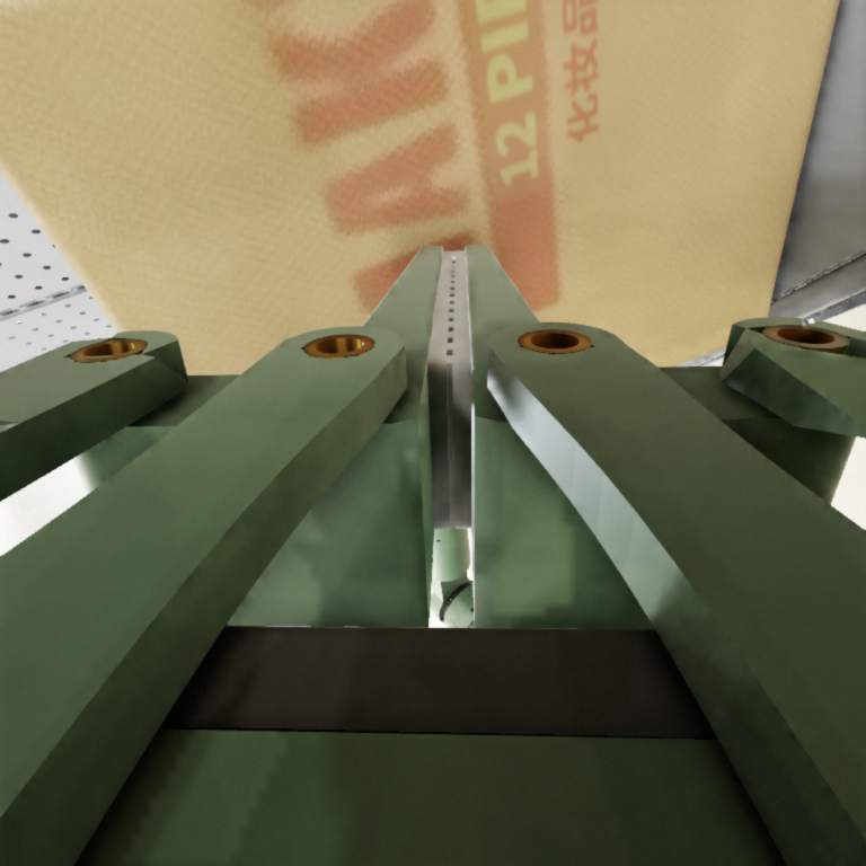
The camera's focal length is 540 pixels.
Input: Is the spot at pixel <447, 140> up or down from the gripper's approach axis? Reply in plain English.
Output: To aim directly at the spot at pixel <447, 140>, the end effector must shift, in its own frame, up.
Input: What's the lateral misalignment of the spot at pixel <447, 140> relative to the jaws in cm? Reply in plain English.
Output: It's 0.2 cm left.
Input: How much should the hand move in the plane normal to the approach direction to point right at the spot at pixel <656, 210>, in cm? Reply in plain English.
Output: Aligning the claw with the spot at pixel <656, 210> in the gripper frame takes 4.9 cm right and 1.6 cm up.
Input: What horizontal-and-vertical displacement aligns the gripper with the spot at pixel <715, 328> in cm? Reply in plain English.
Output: Needs 7.9 cm right and 1.9 cm down to point at the spot at pixel <715, 328>.
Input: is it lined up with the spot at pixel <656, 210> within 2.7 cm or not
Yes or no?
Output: No.
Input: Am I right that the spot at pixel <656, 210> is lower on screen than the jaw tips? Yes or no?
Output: No.
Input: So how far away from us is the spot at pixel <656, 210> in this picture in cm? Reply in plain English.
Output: 13.4 cm.
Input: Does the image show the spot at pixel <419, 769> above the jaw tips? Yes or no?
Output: No.
